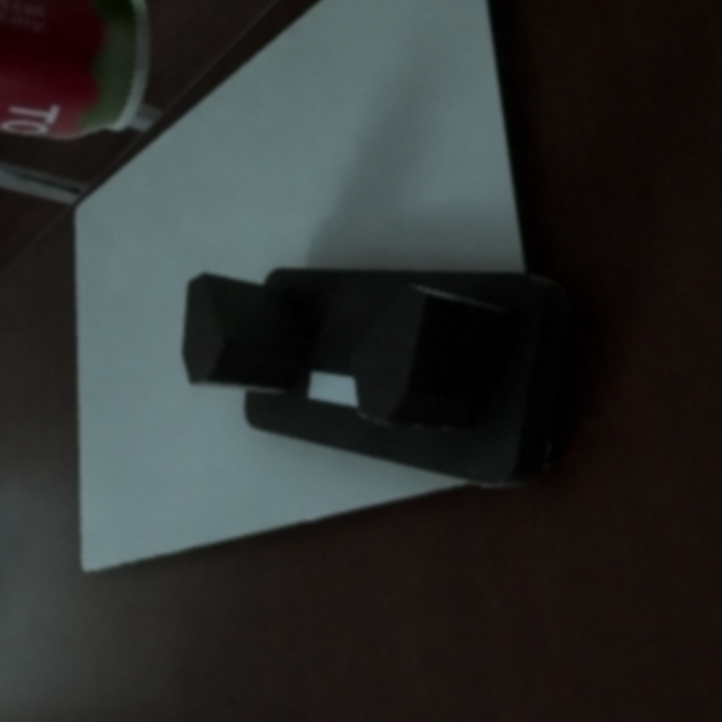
**Is the spot at x=86, y=684 or the spot at x=682, y=700 the nearer one?**
spot at x=682, y=700

**Estimate the camera's range to the black rectangular block near x=459, y=385. Measure in centimeters. Leave out the unit.**
22.8

**How much distance lies between the black rectangular block near x=459, y=385 and the spot at x=410, y=115, point to point (centimeters)? Leave out the unit.**
11.7

**Give me the direct distance from the spot at x=643, y=491 to the spot at x=446, y=408. Measure in centimeters. Leave out the unit.**
5.8

